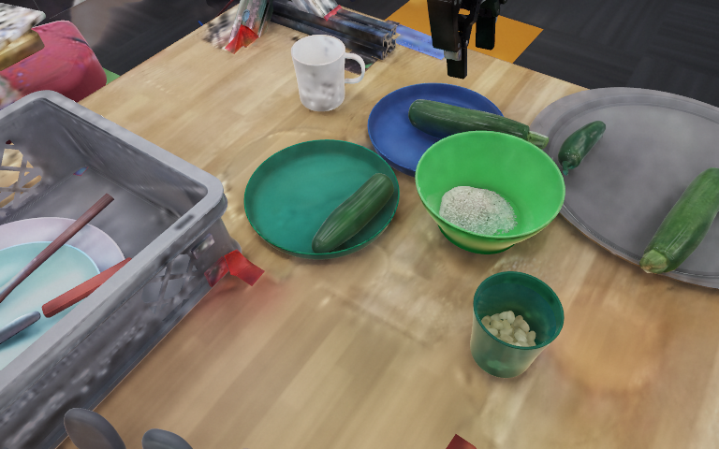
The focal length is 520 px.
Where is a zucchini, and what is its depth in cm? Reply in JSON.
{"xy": [669, 245], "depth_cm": 52.9}
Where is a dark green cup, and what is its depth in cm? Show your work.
Position in the image: (506, 290)
Edge pixels: (473, 358), (544, 282)
Apparent size = sqrt((544 - 473)**2 + (358 - 282)**2) = 104 px
True size ~ 9.7 cm
Distance = focal length * true size / apparent size = 520 * 9.7 / 104 = 48.5 cm
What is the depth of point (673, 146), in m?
0.678
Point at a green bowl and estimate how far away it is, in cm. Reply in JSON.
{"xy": [463, 152], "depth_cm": 61.7}
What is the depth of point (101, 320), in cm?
42.3
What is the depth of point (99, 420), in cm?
33.5
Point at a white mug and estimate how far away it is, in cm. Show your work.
Position in the image: (309, 52)
Edge pixels: (323, 34), (337, 107)
Apparent size = sqrt((337 - 323)**2 + (107 - 34)**2) = 74 px
True size ~ 10.0 cm
Distance = focal length * true size / apparent size = 520 * 10.0 / 74 = 70.3 cm
